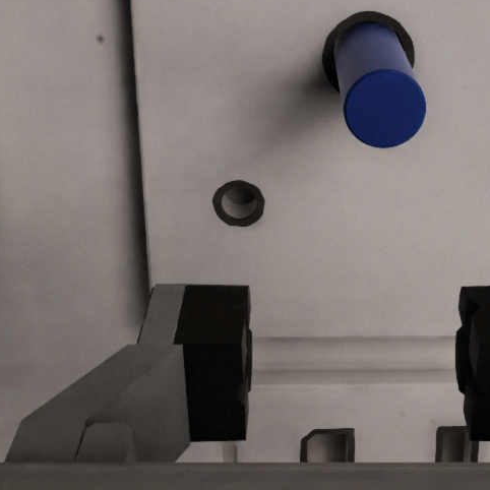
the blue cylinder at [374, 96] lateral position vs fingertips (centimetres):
0.5 right
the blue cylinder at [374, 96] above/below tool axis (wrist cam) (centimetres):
1.9 up
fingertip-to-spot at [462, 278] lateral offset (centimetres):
3.2 right
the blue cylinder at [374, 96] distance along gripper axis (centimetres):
4.7
